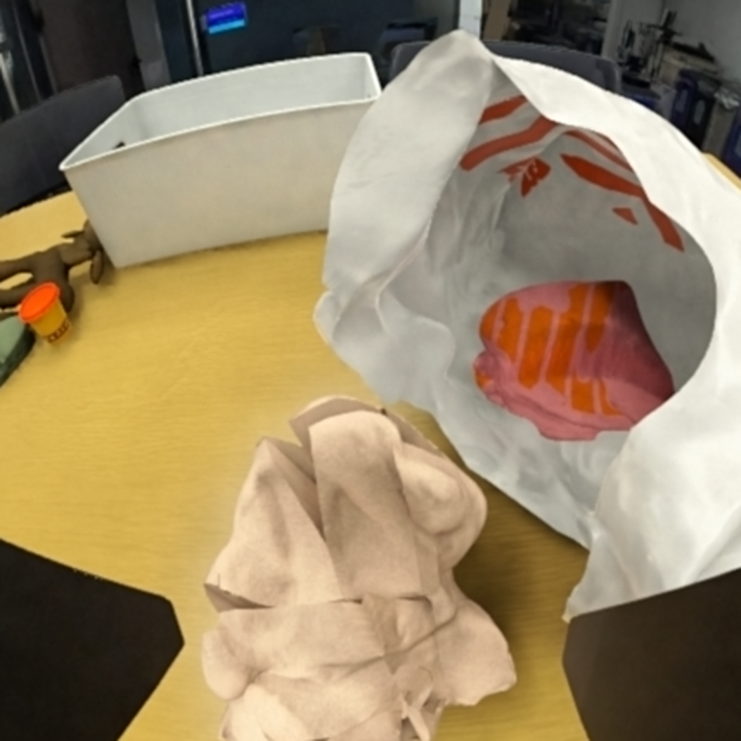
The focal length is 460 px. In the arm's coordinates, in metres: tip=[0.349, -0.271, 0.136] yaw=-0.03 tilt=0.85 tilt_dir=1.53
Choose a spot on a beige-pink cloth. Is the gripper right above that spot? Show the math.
Beige-pink cloth: pixel (388, 646)
Where the gripper would land: (399, 674)
Offset right in the picture ≈ -0.005 m
Offset up in the picture ≈ 0.013 m
Picture right, in the arm's axes = (cos(yaw), sin(yaw)) = (cos(-0.03), sin(-0.03)) = (1.000, -0.030)
Picture up, in the arm's axes = (-sin(yaw), cos(yaw)) = (0.030, 1.000)
Move = offset right * picture right + offset up * picture up = -0.005 * (1.000, -0.030) + 0.013 * (0.030, 1.000) = (-0.005, 0.013) m
Target = tip + move = (0.349, -0.271) + (-0.005, 0.013) = (0.344, -0.258) m
Length of the move = sqrt((-0.005)^2 + 0.013^2) = 0.014 m
Lined up (within 0.02 m)? 0.014 < 0.02, so yes
